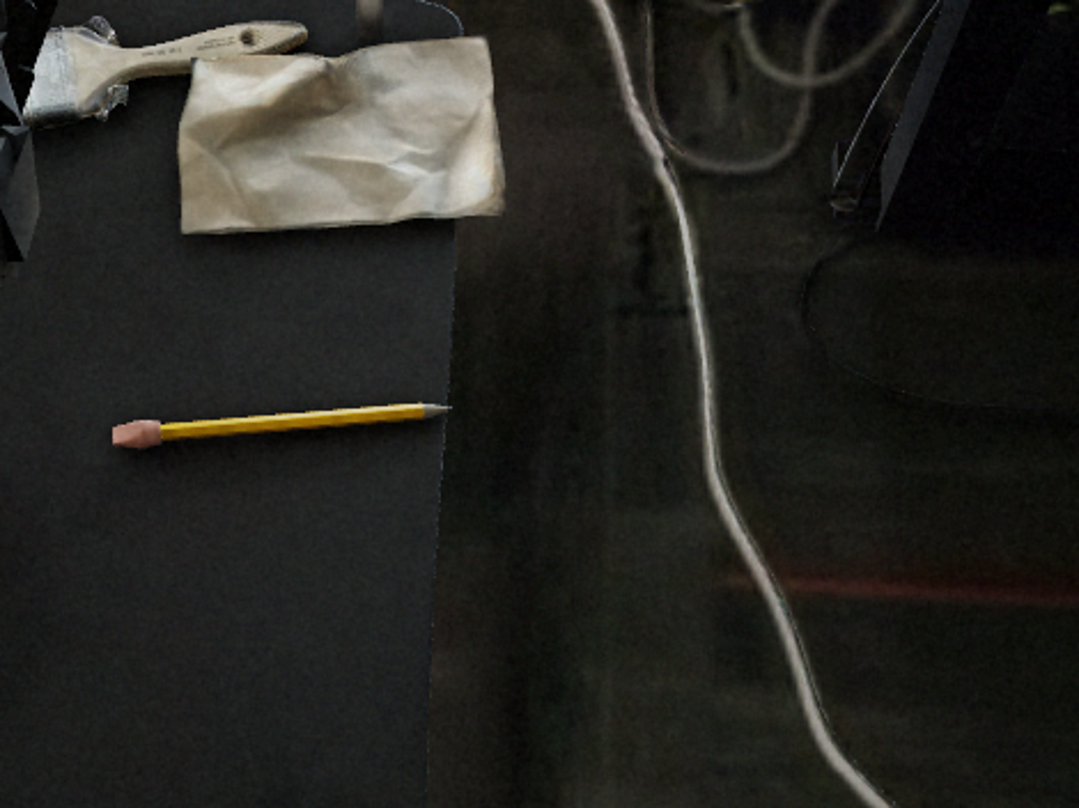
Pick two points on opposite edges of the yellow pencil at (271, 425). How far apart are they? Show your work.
True size ≈ 15.5 cm
Edges: (112, 435), (431, 416)
Size in the image = √((431 − 112)² + (435 − 416)²) = 320 px
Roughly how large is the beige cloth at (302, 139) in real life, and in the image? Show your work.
True size ≈ 16.5 cm
Edges: (177, 149), (498, 124)
Size in the image = √((498 − 177)² + (149 − 124)²) = 322 px
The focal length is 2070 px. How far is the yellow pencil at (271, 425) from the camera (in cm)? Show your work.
Distance = focal length × true size ÷ size in the image = 2070 × 15.5 ÷ 320 = 100.3 cm
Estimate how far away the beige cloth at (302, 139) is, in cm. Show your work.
Distance = focal length × true size ÷ size in the image = 2070 × 16.5 ÷ 322 = 106.1 cm
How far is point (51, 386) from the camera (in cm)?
102.4
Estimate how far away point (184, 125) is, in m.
1.062
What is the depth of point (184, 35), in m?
1.110
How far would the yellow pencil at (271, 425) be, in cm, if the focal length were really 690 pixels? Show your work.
Distance = focal length × true size ÷ size in the image = 690 × 15.5 ÷ 320 = 33.4 cm
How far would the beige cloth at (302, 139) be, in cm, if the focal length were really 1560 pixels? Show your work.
Distance = focal length × true size ÷ size in the image = 1560 × 16.5 ÷ 322 = 79.9 cm
